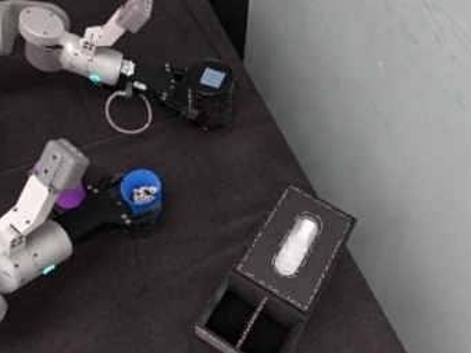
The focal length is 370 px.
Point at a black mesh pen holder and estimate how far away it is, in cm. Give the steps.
Pixel: (200, 72)
Edges: (210, 58), (210, 130)
Size in the image = 130 - 58 = 72 px
Actual size: about 13.1 cm
Depth = focal length * actual size / size in the image = 370 * 13.1 / 72 = 67.3 cm
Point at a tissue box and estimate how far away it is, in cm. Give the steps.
Pixel: (285, 221)
Edges: (261, 225), (329, 266)
Size in the image = sqrt((329 - 261)^2 + (266 - 225)^2) = 79 px
Actual size: about 11.5 cm
Depth = focal length * actual size / size in the image = 370 * 11.5 / 79 = 53.9 cm
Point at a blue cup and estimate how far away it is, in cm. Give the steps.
Pixel: (134, 179)
Edges: (123, 198), (159, 180)
Size in the image = sqrt((159 - 123)^2 + (198 - 180)^2) = 40 px
Actual size: about 6.2 cm
Depth = focal length * actual size / size in the image = 370 * 6.2 / 40 = 57.4 cm
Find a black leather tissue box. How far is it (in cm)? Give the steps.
Pixel: (256, 314)
Edges: (236, 257), (316, 301)
Size in the image = sqrt((316 - 236)^2 + (301 - 257)^2) = 91 px
Actual size: about 12.7 cm
Depth = focal length * actual size / size in the image = 370 * 12.7 / 91 = 51.6 cm
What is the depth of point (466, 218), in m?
0.72
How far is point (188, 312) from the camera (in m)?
0.59
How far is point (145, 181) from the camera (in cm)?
62.2
